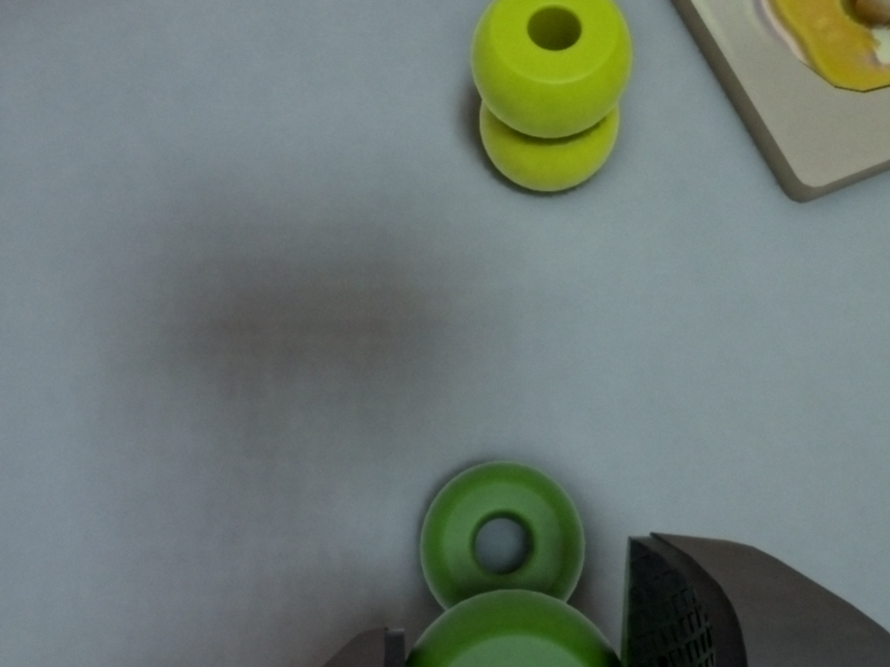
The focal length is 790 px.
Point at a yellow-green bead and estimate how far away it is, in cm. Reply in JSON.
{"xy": [549, 29], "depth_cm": 15.9}
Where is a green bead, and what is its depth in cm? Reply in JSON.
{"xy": [454, 517], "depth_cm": 13.9}
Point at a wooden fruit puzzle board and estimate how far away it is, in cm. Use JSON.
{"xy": [782, 112], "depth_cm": 17.9}
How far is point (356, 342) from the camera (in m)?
0.17
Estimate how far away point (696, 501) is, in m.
0.16
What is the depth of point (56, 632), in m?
0.15
